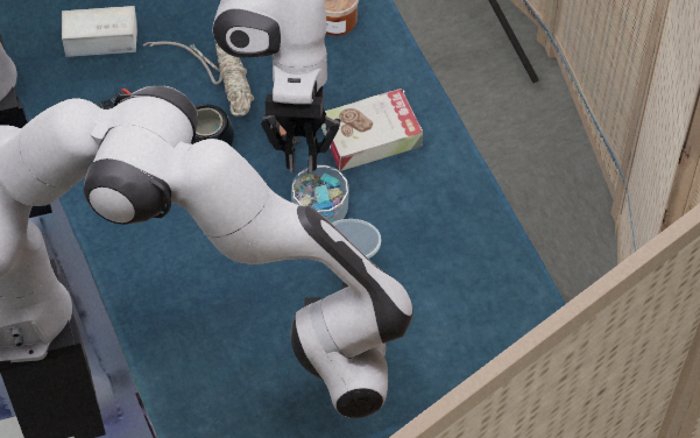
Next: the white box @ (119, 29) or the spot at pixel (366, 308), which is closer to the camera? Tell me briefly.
The spot at pixel (366, 308) is closer.
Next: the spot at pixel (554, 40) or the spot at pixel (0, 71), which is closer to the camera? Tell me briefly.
The spot at pixel (0, 71) is closer.
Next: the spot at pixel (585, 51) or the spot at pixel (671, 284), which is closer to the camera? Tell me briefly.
The spot at pixel (671, 284) is closer.
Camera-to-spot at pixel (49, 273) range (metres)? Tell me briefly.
The camera is 2.84 metres from the spot at pixel (49, 273).
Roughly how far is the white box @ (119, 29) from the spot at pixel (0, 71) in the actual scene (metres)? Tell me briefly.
About 0.23 metres, straight-line.
